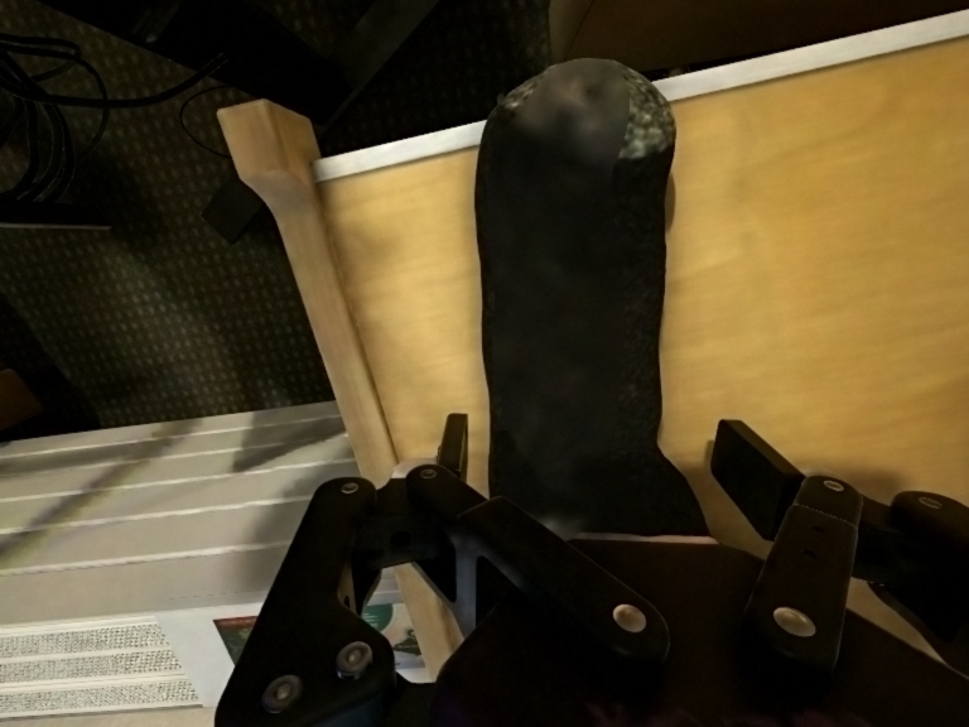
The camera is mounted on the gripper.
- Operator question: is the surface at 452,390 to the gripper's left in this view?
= Yep
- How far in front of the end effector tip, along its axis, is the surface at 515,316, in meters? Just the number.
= 0.017
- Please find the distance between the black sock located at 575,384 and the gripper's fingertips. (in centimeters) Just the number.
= 1.6
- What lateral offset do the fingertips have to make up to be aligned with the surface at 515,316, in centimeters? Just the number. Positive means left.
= 2.6
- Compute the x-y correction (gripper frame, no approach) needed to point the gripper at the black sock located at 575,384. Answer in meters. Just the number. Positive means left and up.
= (0.001, 0.011)
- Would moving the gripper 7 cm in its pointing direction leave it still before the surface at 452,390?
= Nope
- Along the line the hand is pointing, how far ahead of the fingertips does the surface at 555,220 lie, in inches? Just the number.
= 0.5
